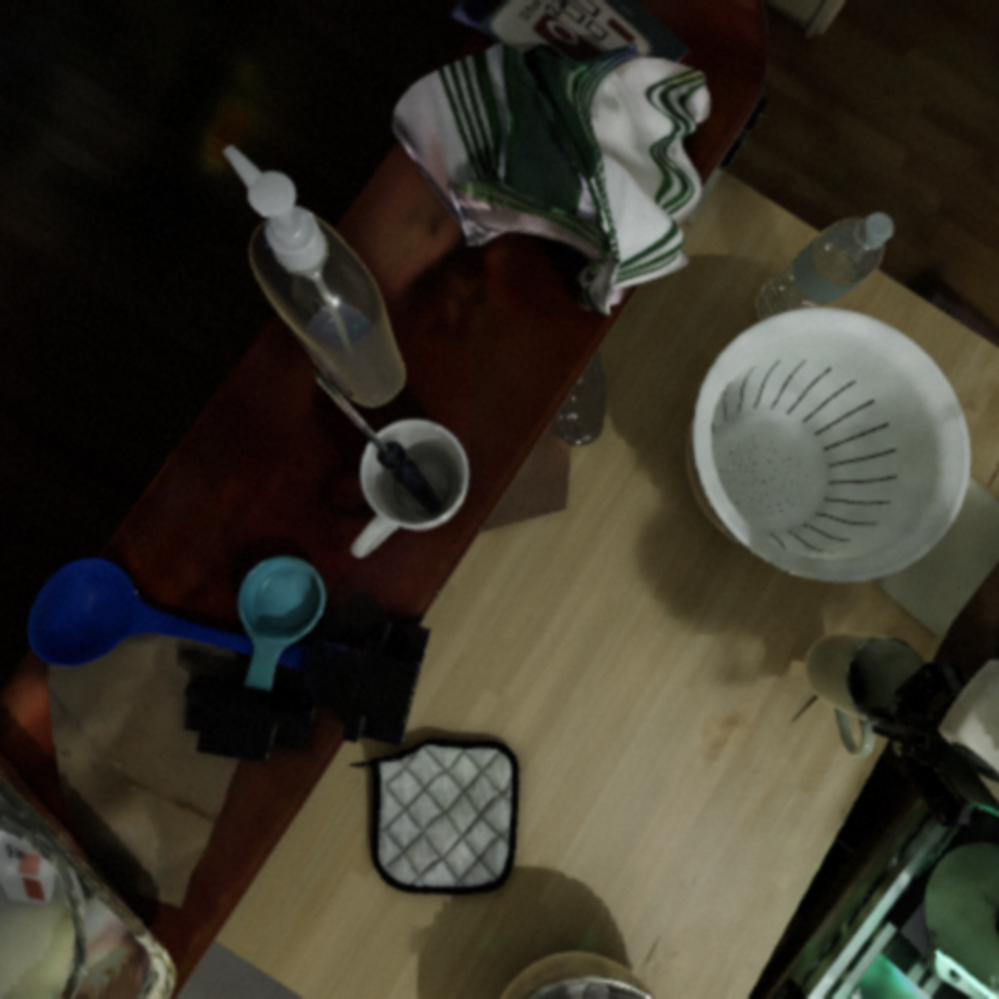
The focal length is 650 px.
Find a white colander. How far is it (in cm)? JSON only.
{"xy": [748, 456], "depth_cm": 76.3}
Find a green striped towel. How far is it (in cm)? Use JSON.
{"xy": [558, 142], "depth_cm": 45.5}
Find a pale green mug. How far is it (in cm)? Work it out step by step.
Location: (885, 658)
Edge pixels: (833, 707), (901, 639)
Span in pixels = √((901 − 833)² + (707 − 639)²) = 96 px
Real span ≈ 9.1 cm
Depth = focal length × real span ÷ span in pixels = 650 × 9.1 ÷ 96 = 61.6 cm
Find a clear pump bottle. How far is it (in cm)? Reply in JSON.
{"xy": [340, 284], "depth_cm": 39.9}
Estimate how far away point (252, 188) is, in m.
0.33
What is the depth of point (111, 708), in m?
0.55
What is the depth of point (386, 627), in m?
0.54
